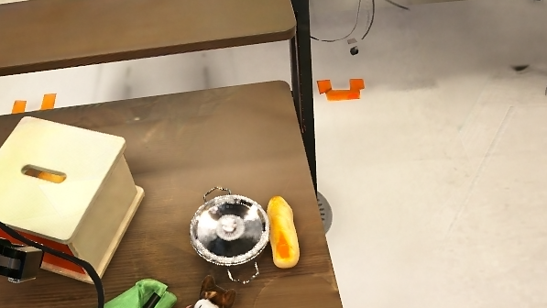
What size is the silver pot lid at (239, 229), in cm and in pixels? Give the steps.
True size: about 9.9 cm
Endpoints: (189, 229), (270, 229)
Size in pixels = 270 - 189 = 81 px
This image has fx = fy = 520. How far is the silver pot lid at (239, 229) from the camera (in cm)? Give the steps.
Depth = focal length * true size / size in pixels = 520 * 9.9 / 81 = 63.6 cm
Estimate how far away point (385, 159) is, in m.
1.606
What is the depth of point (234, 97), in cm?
80.6
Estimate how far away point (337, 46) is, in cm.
189.6
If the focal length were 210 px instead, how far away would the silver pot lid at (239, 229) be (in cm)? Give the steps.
Depth = focal length * true size / size in pixels = 210 * 9.9 / 81 = 25.7 cm
